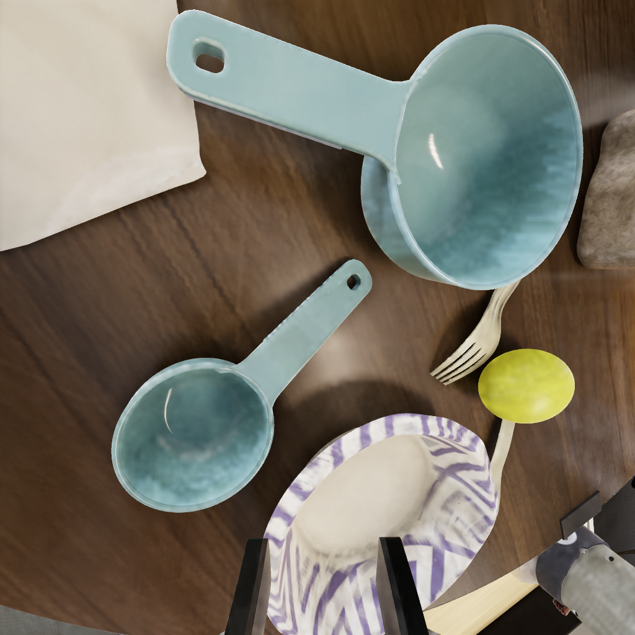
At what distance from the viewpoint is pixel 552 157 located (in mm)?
125

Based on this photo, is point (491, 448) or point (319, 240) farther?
point (491, 448)

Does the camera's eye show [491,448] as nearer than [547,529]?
Yes

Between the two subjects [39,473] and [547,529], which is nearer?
[39,473]

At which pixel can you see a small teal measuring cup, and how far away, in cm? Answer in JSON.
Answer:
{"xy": [164, 440], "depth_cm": 13.6}

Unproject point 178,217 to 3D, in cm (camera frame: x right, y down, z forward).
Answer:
(-6.3, -4.5, 12.8)

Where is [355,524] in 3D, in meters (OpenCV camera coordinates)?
(0.026, 0.142, 0.193)

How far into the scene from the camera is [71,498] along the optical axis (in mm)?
138

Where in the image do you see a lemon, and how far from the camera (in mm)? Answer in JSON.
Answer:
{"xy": [524, 399], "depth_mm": 162}

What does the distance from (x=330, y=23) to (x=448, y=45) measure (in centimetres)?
7.0

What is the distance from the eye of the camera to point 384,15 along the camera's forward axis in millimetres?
136

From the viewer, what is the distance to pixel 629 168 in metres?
0.173

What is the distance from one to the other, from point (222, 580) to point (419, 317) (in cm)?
20.2

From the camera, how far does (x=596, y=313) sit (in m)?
0.225

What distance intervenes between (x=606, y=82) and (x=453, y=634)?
3.458 ft

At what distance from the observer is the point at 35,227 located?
11.3cm

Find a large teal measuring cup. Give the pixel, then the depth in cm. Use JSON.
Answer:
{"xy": [503, 203], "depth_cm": 14.8}

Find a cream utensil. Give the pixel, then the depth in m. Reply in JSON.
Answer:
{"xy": [489, 329], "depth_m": 0.176}

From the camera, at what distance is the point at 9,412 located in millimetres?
123

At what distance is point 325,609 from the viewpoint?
168 mm

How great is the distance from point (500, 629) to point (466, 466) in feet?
3.059
